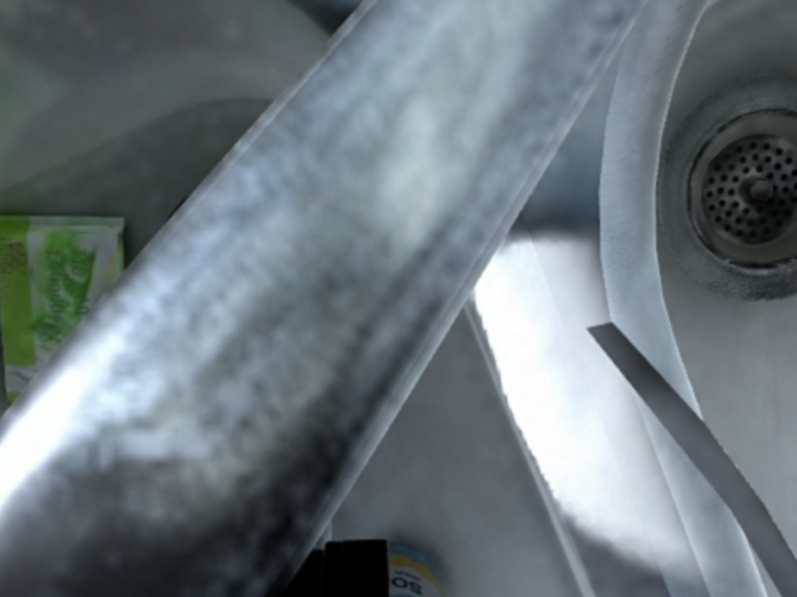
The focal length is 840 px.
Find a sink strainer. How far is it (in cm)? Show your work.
Pixel: (794, 184)
Edges: (765, 108), (765, 268)
Apparent size = 268 - 108 = 160 px
Actual size ~ 8.2 cm
Distance from the camera = focal length * actual size / apparent size = 840 * 8.2 / 160 = 43.0 cm
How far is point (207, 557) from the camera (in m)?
0.067
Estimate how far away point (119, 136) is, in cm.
46.9
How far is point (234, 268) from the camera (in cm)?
7.1
